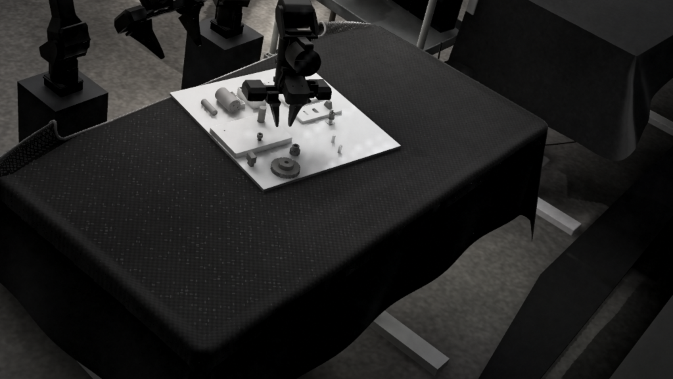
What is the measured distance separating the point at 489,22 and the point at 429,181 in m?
1.26

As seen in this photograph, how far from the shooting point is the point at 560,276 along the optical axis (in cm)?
312.5

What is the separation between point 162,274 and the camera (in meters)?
1.67

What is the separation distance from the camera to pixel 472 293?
117.90 inches

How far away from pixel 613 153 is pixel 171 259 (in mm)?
1771

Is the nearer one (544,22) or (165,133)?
(165,133)

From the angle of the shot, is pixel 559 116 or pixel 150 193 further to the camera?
pixel 559 116

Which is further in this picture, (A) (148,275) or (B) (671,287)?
(B) (671,287)

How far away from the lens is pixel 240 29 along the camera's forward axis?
239.7 cm

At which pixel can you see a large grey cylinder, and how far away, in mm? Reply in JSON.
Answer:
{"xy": [235, 104], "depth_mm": 2095}

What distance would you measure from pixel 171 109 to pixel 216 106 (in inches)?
3.98

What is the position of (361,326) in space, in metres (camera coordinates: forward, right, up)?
(2.003, 0.055, -0.294)

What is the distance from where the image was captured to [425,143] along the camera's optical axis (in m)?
2.17

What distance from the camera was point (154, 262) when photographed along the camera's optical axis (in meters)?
1.69

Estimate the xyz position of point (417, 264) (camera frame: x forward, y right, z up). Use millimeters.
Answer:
(2095, 182, -170)

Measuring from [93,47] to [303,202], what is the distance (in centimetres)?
210.7

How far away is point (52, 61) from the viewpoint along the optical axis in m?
1.98

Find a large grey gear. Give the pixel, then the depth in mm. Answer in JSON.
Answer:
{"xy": [292, 171], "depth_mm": 1957}

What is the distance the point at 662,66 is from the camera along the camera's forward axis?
9.933 feet
